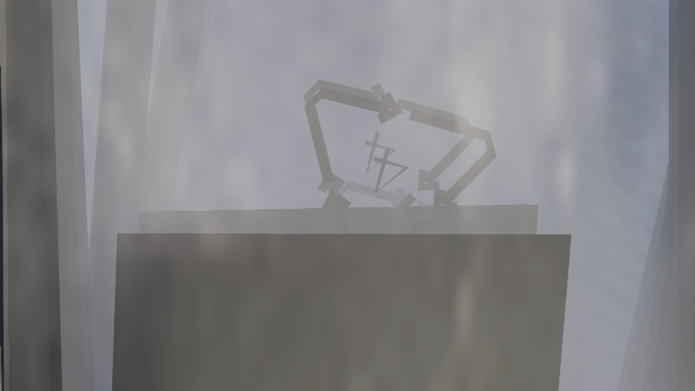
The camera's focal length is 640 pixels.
[request] Would point (2, 186) be more than 10 cm from the camera in this shot?
[reply] no
[request] From the camera, how far is point (1, 248)? Answer in centimeters. Number only.
[reply] 6.1
[request] how far away is point (2, 361) from the camera in this shot
Answer in centimeters. Number only.
[reply] 6.1
[request] is point (2, 182) closer than 4 cm to the camera
[reply] no
